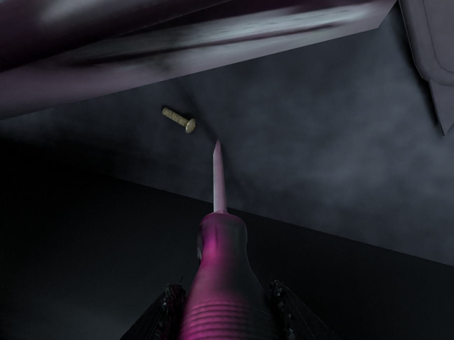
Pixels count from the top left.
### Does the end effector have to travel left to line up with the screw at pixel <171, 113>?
Yes.

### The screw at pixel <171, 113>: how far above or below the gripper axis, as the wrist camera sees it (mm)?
Up by 10 millimetres.

